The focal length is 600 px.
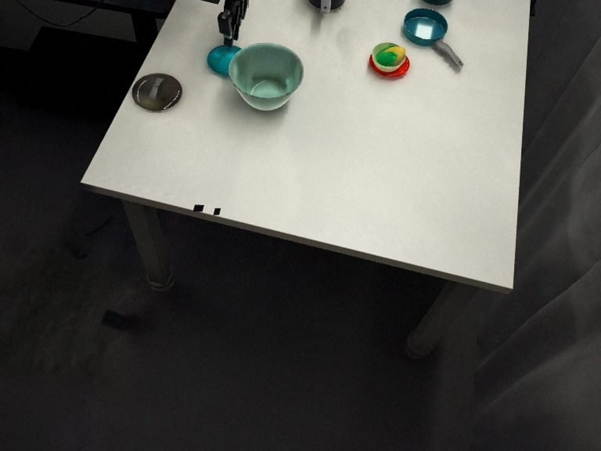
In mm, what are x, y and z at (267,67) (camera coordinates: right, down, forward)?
(-78, -370, 1417)

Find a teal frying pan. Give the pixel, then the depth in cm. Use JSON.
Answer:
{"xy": [419, 27], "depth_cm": 157.1}

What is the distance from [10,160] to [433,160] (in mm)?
1588

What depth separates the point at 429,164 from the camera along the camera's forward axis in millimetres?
1353

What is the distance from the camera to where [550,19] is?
7.220 ft

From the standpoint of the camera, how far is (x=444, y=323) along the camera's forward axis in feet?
5.362

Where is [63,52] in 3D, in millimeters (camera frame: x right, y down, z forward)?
(-885, -648, 2260)

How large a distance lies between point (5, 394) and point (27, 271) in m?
0.401

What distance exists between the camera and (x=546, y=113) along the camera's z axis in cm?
215.0

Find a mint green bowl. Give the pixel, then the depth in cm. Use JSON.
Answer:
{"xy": [257, 76], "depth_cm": 142.3}

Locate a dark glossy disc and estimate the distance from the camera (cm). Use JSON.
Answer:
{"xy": [170, 91], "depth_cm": 138.8}

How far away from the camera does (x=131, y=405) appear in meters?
1.790

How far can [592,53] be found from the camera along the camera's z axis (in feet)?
5.549

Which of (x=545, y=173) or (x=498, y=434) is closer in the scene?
(x=498, y=434)

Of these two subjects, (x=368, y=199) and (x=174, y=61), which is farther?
(x=174, y=61)

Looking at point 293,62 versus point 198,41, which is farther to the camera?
point 198,41

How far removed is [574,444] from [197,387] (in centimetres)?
106.0

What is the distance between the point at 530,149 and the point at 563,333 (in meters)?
0.880

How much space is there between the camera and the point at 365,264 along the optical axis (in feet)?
6.834

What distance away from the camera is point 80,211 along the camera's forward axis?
6.909 ft
